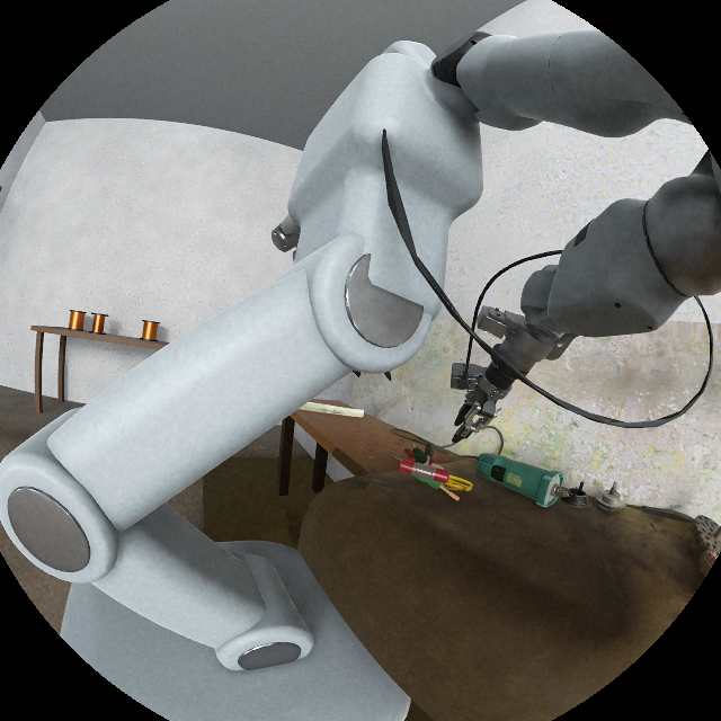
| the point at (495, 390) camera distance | 0.394 m. |
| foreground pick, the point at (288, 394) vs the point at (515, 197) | The point at (288, 394). |
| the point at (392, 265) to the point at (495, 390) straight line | 0.256 m. |
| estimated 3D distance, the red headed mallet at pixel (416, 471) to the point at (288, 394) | 0.353 m. |
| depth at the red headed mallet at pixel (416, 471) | 0.498 m. |
